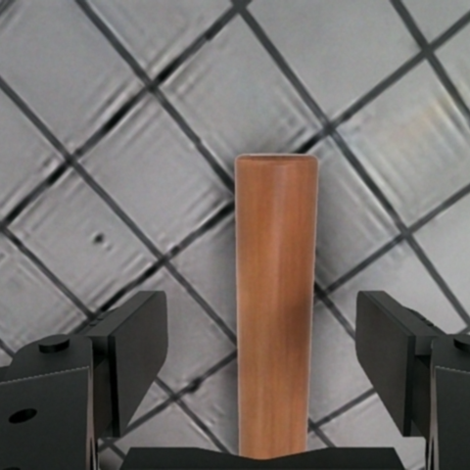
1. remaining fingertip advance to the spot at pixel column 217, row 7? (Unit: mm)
approximately 17 millimetres
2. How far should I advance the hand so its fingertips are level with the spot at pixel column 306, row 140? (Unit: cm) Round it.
approximately 2 centimetres
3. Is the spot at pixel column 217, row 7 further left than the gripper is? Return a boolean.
true
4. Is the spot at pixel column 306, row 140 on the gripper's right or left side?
right
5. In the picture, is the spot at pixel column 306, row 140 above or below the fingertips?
above
